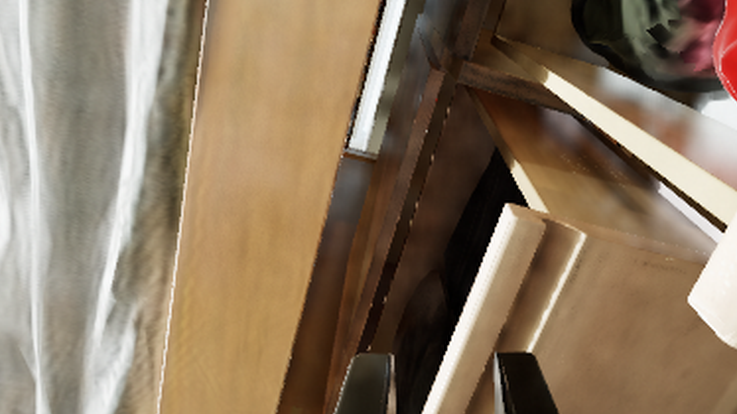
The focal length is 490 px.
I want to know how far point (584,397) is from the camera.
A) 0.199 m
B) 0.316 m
B

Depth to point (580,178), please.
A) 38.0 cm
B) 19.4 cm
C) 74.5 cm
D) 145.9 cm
A

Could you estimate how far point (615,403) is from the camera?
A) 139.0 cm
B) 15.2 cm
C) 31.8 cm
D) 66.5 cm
C

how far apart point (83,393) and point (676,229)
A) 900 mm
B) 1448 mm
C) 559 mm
C

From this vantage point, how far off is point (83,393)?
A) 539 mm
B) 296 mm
A

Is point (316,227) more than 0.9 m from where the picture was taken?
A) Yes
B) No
B

